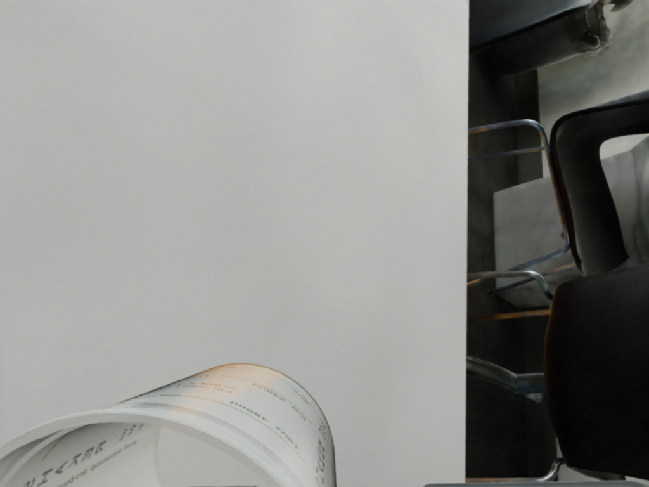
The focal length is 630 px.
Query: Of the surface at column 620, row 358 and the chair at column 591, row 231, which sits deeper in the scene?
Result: chair at column 591, row 231
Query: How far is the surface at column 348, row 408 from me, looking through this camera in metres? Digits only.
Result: 0.41
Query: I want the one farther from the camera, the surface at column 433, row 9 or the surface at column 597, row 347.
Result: surface at column 597, row 347
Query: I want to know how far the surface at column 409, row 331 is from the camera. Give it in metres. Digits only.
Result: 0.49
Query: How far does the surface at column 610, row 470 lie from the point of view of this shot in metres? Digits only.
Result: 1.26
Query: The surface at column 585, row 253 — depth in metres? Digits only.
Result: 1.77
